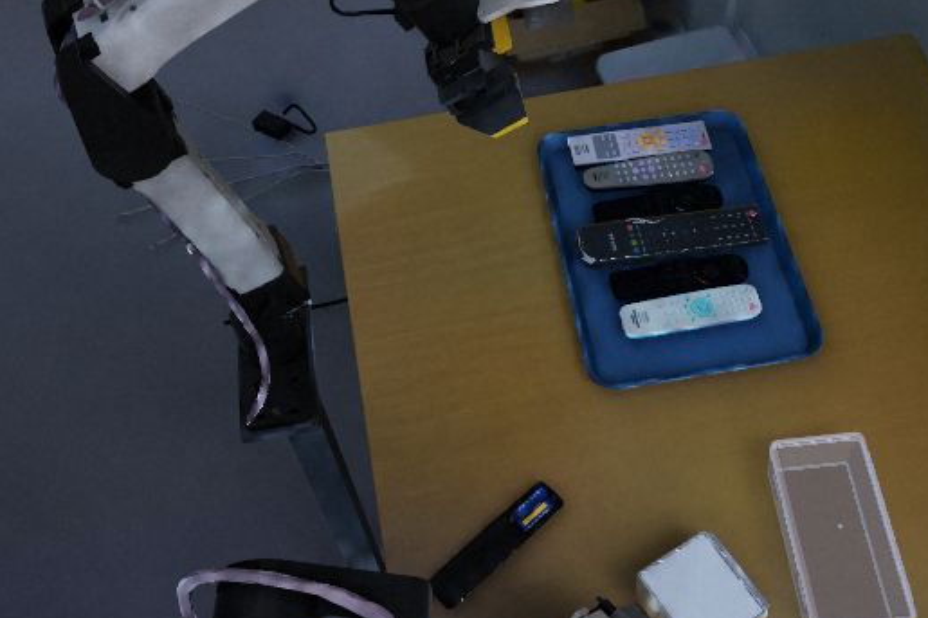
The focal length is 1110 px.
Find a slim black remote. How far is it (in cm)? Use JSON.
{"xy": [627, 289], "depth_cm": 122.3}
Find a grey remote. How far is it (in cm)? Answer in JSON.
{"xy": [622, 177], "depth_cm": 131.1}
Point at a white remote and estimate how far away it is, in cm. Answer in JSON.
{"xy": [700, 303], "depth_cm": 120.4}
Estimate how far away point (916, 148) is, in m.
1.37
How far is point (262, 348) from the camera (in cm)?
105.4
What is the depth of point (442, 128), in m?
1.39
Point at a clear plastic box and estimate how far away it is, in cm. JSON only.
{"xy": [858, 545], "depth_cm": 101.1}
